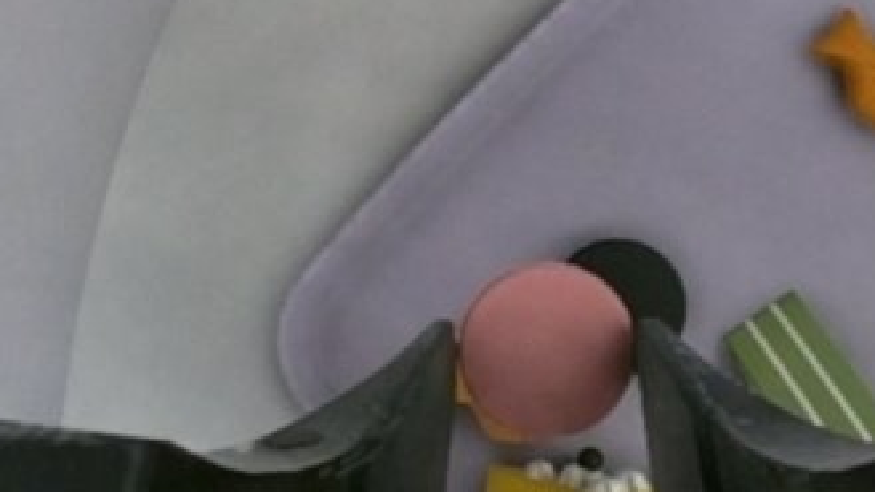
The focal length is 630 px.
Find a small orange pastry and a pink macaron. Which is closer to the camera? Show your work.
Small orange pastry: pixel (868, 73), depth ≈ 19.1 cm
Pink macaron: pixel (554, 336), depth ≈ 15.2 cm
Comparison: 15.2 < 19.1
Closer to the camera: pink macaron
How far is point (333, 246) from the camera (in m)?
0.21
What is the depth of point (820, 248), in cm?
20.8
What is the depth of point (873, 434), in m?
0.17
